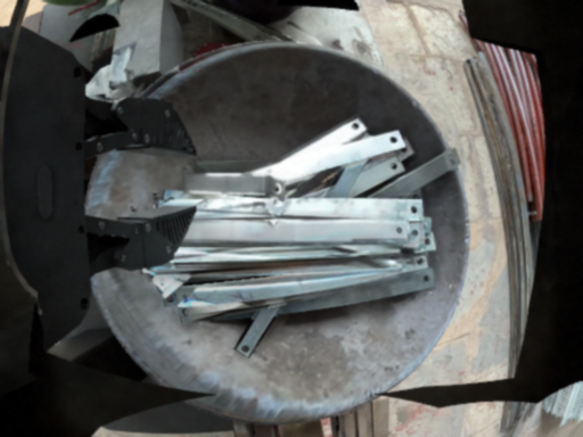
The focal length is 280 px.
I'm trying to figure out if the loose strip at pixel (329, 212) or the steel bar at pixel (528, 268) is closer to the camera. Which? the loose strip
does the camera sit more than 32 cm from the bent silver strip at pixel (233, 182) no
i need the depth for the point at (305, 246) about 22.5 cm
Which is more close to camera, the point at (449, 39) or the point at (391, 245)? the point at (391, 245)
